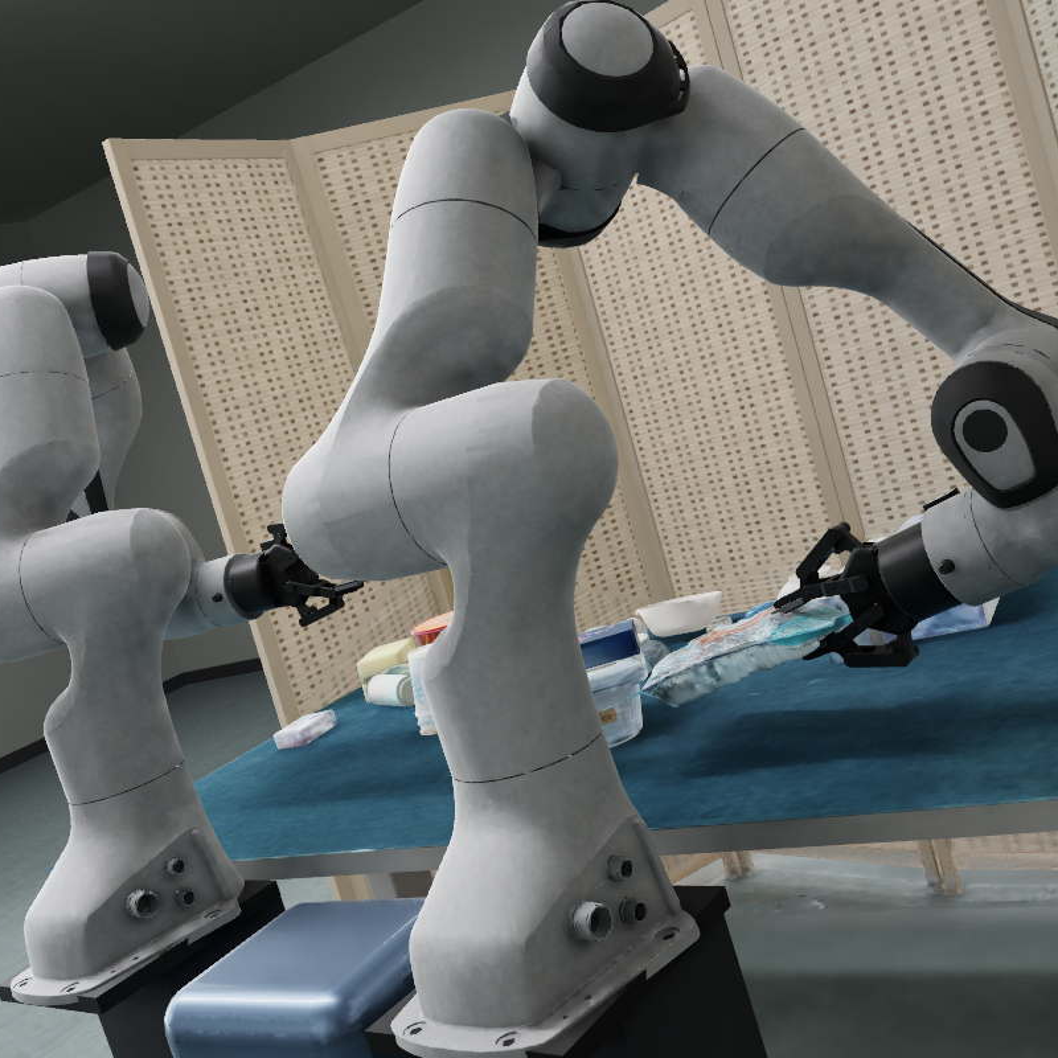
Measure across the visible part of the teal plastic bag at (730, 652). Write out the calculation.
Actual size ≈ 19.0 cm
Opposite edges: (643, 687), (839, 610)
Size in pixels = √((839 - 643)² + (687 - 610)²) = 211 px
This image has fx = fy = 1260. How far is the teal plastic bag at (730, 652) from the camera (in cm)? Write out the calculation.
Distance = focal length · actual size / size in pixels = 1260 · 19.0 / 211 = 113.5 cm
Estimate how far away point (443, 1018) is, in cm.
79.8
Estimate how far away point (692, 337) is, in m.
2.43
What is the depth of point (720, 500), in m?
2.49
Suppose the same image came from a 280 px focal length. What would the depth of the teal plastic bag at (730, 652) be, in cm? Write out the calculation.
Distance = focal length · actual size / size in pixels = 280 · 19.0 / 211 = 25.2 cm
